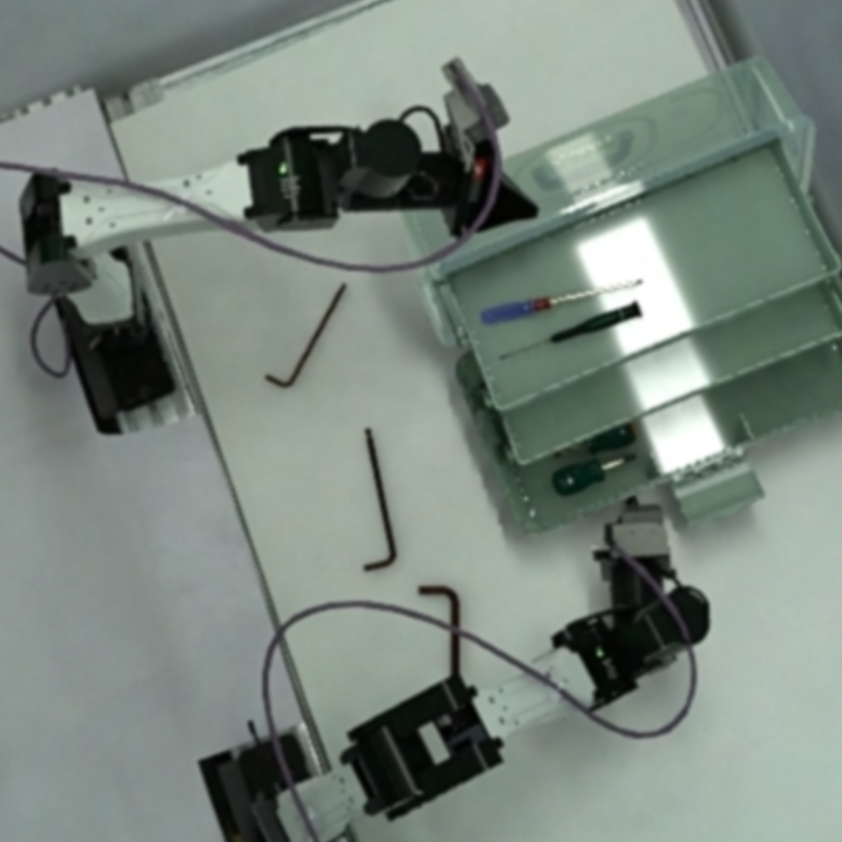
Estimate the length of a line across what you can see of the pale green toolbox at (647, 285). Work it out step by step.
Actual size: about 45.5 cm
Opposite edges: (582, 126), (740, 510)
Size in the image = sqrt((740 - 582)^2 + (510 - 126)^2) = 415 px
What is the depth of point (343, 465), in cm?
215.4
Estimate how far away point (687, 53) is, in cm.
222.3
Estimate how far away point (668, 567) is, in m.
1.962
